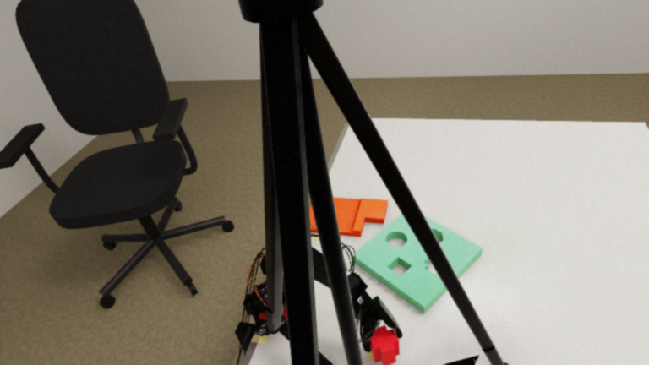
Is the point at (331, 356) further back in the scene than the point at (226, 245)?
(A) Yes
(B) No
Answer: (B)
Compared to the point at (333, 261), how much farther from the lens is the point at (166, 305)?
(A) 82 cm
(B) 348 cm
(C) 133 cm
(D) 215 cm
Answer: (C)
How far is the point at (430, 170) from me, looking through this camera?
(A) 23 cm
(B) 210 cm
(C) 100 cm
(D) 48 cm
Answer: (C)
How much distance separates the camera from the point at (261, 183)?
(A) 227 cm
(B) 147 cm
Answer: (A)
